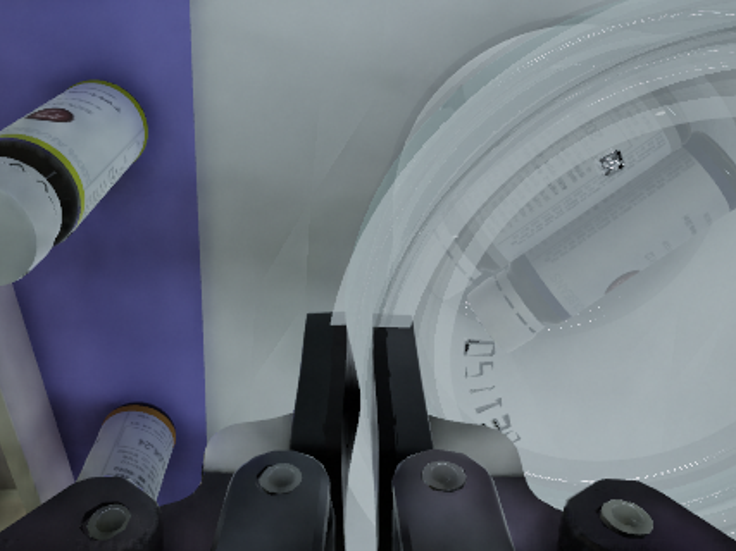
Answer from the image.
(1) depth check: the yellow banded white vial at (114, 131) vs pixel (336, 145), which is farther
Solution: pixel (336, 145)
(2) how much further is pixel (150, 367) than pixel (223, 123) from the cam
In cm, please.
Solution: 3.3
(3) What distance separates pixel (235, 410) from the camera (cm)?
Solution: 24.0
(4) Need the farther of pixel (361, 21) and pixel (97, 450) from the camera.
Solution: pixel (97, 450)
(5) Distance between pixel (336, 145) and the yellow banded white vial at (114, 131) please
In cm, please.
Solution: 6.1
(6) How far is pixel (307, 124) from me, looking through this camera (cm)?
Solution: 19.6
